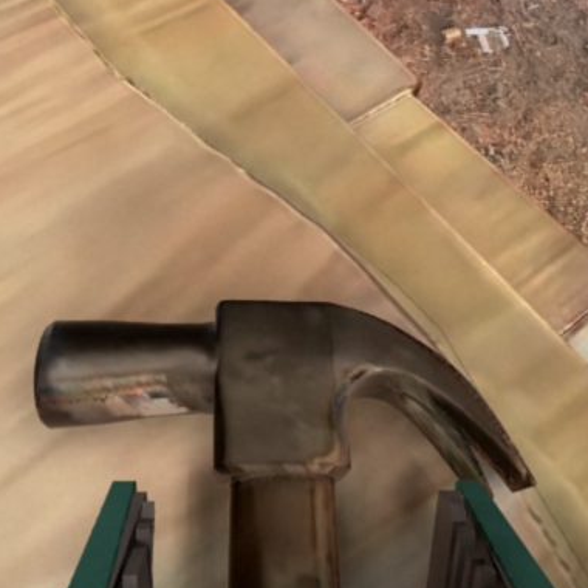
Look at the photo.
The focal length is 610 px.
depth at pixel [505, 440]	14.9 cm.
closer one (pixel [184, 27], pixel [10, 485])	Pixel [10, 485].
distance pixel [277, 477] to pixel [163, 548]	4.1 cm.
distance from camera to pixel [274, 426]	14.7 cm.
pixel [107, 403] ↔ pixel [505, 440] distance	9.7 cm.
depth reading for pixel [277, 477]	14.4 cm.
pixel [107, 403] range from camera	14.9 cm.
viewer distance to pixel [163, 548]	15.7 cm.
